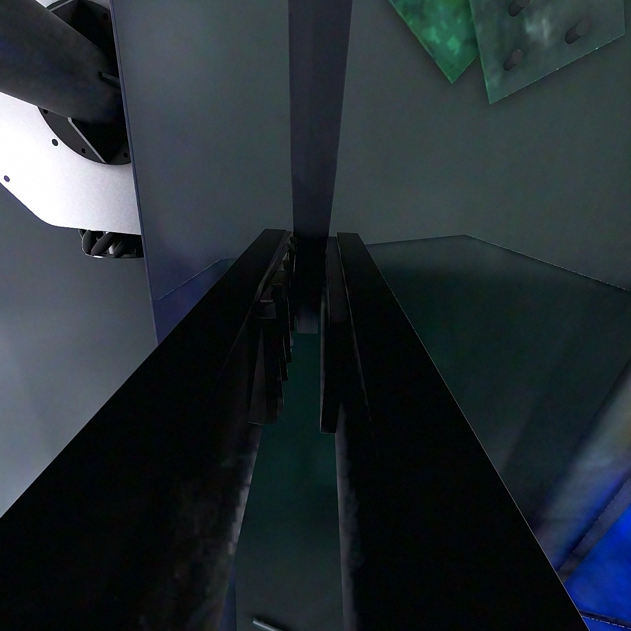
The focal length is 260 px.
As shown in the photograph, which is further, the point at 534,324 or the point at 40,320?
the point at 40,320

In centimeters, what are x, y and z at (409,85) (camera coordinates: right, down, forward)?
(4.8, -11.7, 13.0)

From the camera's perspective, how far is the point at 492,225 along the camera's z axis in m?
0.152

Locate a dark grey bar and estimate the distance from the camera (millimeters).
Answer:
(310, 49), 50 millimeters

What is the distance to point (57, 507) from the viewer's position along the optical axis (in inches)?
0.61

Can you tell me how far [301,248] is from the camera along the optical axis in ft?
0.239

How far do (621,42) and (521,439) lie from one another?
0.812ft

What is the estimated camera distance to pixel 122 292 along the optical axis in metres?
0.966

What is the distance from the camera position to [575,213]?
14.8cm

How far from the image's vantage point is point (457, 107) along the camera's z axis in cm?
13.3

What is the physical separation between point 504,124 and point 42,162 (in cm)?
82.1

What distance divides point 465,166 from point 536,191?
43 millimetres

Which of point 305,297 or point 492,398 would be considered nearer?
point 305,297

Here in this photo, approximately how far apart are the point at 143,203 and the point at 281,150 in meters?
0.090

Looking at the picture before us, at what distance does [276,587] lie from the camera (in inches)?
11.91

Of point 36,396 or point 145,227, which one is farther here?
point 36,396

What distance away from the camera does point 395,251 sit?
0.161 metres

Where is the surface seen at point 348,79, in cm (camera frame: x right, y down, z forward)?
(1.7, -12.0, 13.0)
